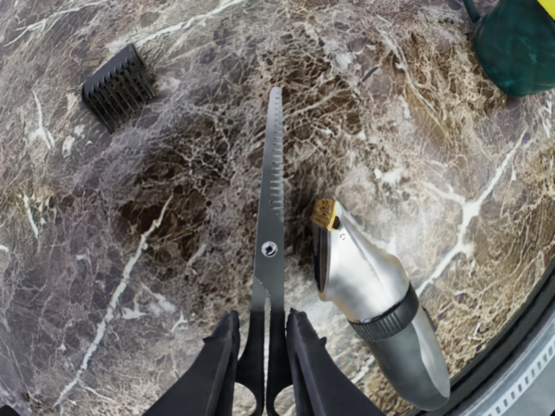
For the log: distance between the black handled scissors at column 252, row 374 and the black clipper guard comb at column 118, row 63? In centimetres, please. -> I get 19.6 cm.
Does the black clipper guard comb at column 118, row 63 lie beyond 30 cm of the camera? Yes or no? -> No.
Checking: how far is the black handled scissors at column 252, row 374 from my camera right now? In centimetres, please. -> 9.5 cm or so.
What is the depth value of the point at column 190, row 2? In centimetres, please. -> It's about 15.0 cm away.
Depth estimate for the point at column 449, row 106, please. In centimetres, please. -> 15.2 cm from the camera.
